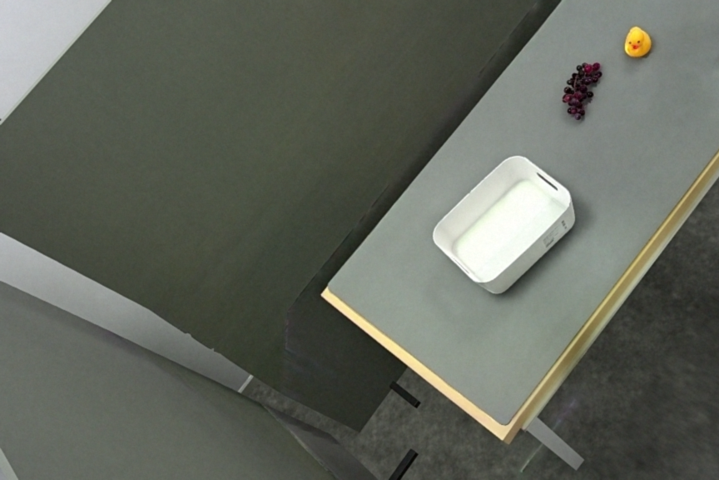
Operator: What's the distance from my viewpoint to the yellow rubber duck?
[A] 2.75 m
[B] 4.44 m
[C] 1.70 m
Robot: [C]
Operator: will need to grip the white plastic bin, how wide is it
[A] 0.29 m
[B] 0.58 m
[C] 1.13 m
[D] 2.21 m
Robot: [A]
